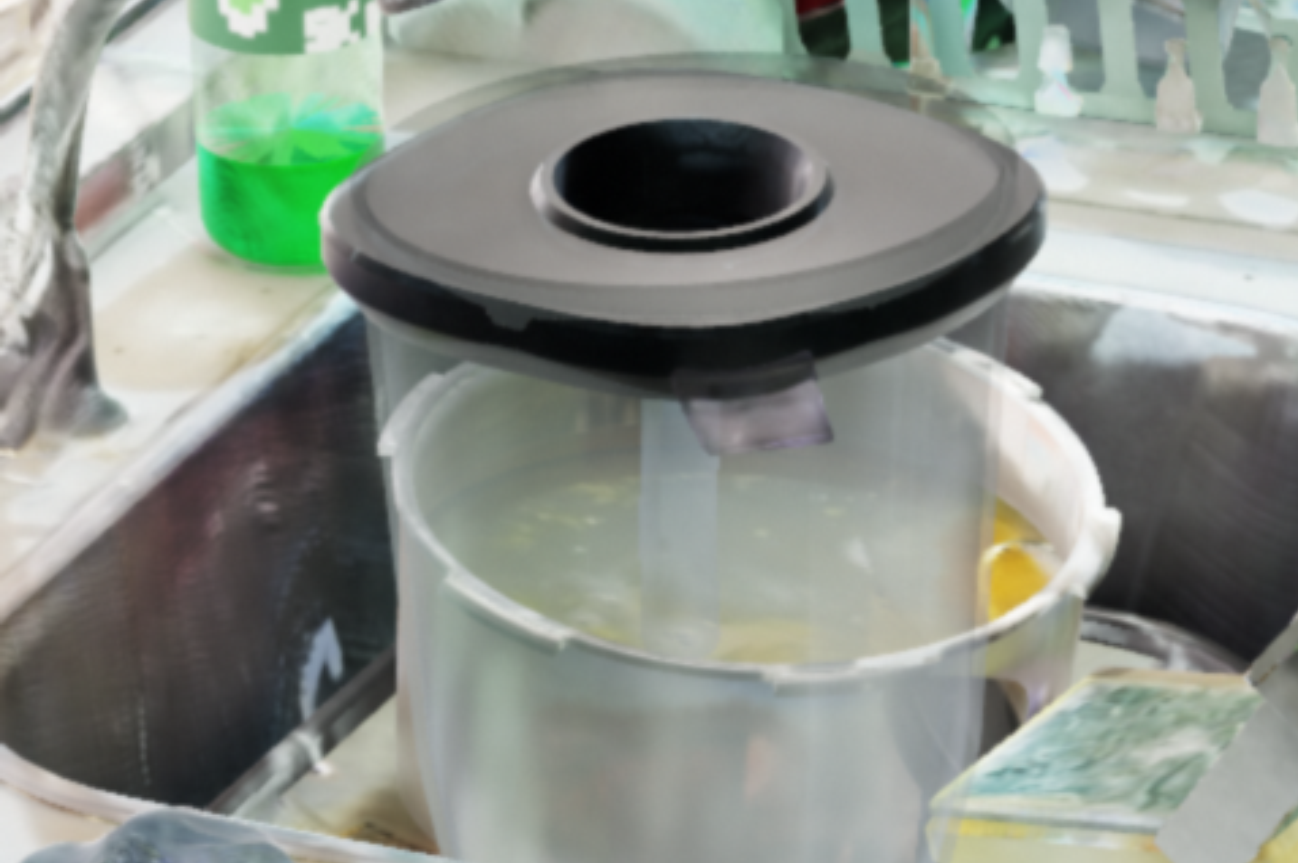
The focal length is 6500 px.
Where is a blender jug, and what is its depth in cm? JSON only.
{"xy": [745, 554], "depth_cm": 145.7}
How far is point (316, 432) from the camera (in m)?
2.05
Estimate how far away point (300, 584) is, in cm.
205.0
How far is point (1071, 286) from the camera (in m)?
2.09
